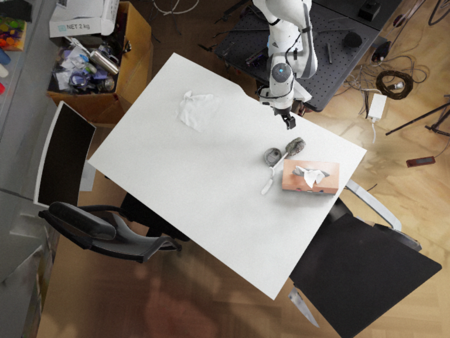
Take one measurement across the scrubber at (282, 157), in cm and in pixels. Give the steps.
Physical span ≈ 20.4 cm
Edge pixels: (270, 168), (303, 139)
Span in the image = √((303 − 270)² + (168 − 139)²) = 44 px
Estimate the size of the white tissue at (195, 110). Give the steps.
Physical span ≈ 19.3 cm
Edge pixels: (187, 125), (205, 95)
Span in the image = √((205 − 187)² + (125 − 95)²) = 35 px
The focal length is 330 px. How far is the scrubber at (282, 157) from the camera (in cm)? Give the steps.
Depth = focal length × physical span / span in the image = 330 × 20.4 / 44 = 153.0 cm
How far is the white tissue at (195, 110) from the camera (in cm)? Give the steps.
Depth = focal length × physical span / span in the image = 330 × 19.3 / 35 = 182.0 cm
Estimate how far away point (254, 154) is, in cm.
161.2
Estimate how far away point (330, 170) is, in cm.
139.2
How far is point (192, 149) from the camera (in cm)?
168.3
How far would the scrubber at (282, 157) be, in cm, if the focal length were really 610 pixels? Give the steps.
Depth = focal length × physical span / span in the image = 610 × 20.4 / 44 = 282.8 cm
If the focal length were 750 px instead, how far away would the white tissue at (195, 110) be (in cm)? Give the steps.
Depth = focal length × physical span / span in the image = 750 × 19.3 / 35 = 413.6 cm
